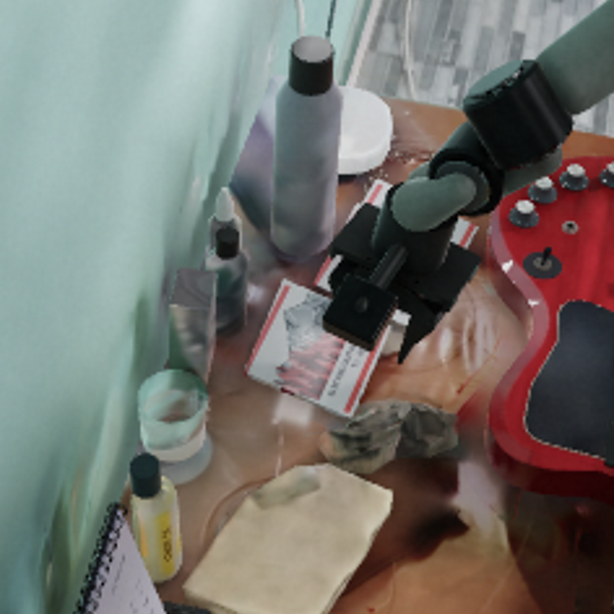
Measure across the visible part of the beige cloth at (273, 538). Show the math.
Real size ≈ 10.1 cm
Edge pixels: (234, 512), (345, 586)
Size in pixels = √((345 - 234)² + (586 - 512)²) = 133 px
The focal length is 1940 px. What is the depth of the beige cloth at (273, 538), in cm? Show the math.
Depth = focal length × real size / size in pixels = 1940 × 10.1 / 133 = 147.3 cm
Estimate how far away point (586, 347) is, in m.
1.52
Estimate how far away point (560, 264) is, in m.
1.59
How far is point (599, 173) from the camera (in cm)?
168.2
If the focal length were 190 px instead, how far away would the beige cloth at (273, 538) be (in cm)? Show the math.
Depth = focal length × real size / size in pixels = 190 × 10.1 / 133 = 14.4 cm
